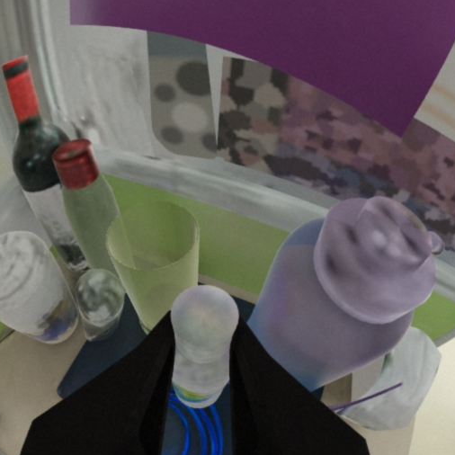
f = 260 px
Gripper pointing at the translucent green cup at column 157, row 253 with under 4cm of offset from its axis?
no
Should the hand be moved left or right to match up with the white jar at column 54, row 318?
Left!
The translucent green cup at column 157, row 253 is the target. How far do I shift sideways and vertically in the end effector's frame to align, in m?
Move the gripper 0.058m to the left and 0.056m down.
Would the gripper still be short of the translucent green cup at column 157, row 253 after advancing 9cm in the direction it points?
yes
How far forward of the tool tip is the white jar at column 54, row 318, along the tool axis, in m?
Something like 0.095m.
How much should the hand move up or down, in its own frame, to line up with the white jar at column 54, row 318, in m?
The TCP, moving up or down in the tool frame to center on the white jar at column 54, row 318, needs to go 0.104m down.
